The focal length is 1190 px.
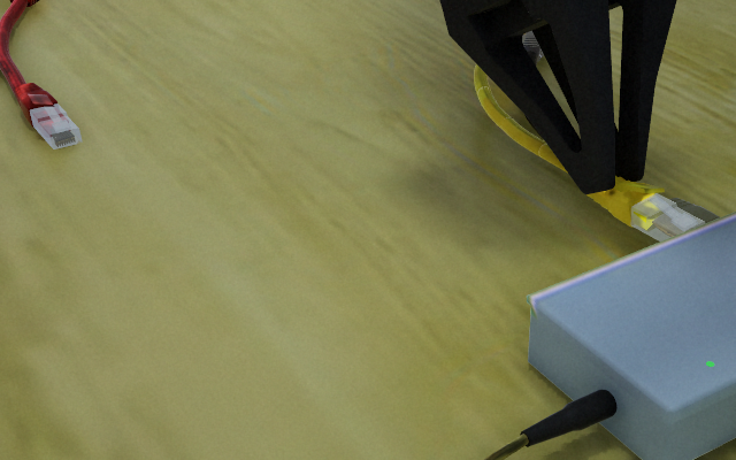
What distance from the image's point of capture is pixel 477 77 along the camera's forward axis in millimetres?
485

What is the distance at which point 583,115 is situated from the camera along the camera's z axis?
390mm

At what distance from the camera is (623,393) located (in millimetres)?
318

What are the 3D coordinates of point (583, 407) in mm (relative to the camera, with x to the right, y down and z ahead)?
(57, 47, 318)

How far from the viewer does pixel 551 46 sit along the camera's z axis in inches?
16.83

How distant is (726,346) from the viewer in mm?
323

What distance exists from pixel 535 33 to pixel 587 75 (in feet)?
0.196

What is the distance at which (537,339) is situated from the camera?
34.7 centimetres

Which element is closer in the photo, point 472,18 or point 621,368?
point 621,368

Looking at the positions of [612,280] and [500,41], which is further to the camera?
[500,41]

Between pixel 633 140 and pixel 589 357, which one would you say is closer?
pixel 589 357

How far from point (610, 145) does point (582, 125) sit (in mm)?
11

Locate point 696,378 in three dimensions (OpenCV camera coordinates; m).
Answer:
(0.086, 0.039, 0.312)

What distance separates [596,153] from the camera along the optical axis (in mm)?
393

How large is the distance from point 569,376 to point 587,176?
0.291ft

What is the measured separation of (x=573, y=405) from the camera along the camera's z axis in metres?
0.318
